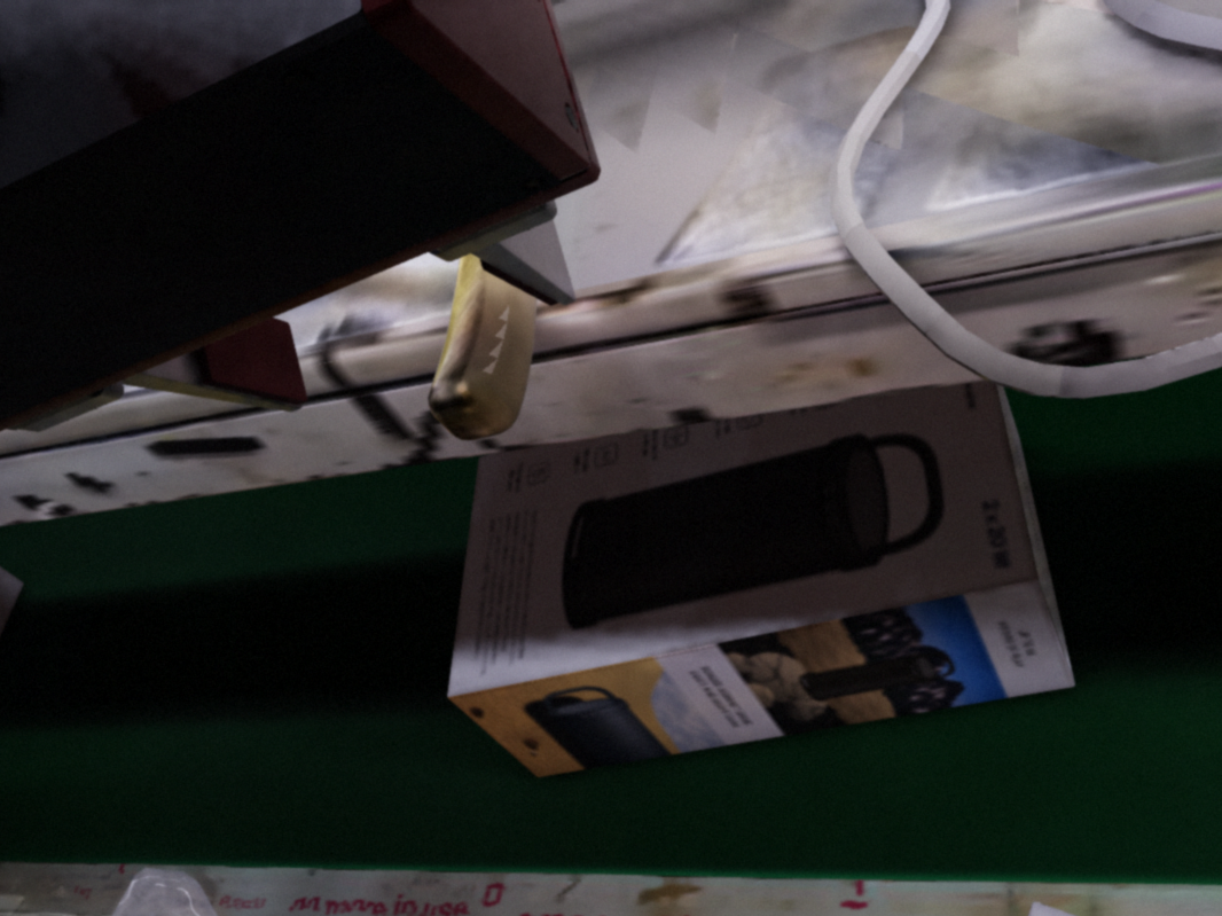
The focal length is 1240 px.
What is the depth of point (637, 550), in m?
0.77
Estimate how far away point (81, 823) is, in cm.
101.4
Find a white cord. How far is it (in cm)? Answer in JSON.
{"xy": [961, 344], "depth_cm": 31.2}
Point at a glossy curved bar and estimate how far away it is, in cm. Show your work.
Location: (485, 353)
Endpoints: (445, 342), (531, 361)
Size in the image = sqrt((531 - 445)**2 + (361 - 342)**2) = 88 px
Physical size ~ 2.5 cm
Depth = focal length * physical size / size in the image = 1240 * 2.5 / 88 = 35.2 cm
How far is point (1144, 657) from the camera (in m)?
0.72
